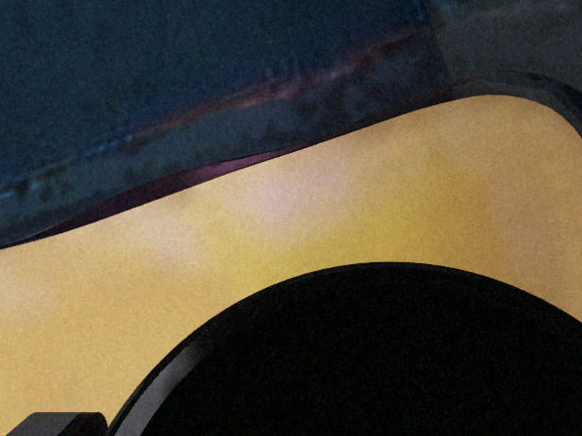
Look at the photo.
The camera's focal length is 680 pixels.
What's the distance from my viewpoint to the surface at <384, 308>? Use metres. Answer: Roughly 0.078 m from the viewpoint.
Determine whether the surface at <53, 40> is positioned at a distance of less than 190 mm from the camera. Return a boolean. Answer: false
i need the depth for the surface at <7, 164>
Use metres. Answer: Depth: 0.278 m.
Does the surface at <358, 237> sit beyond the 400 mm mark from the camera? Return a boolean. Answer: false
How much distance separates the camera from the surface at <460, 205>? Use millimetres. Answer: Roughly 201 mm.
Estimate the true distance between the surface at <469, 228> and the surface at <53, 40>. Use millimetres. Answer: Straight line: 184 mm.
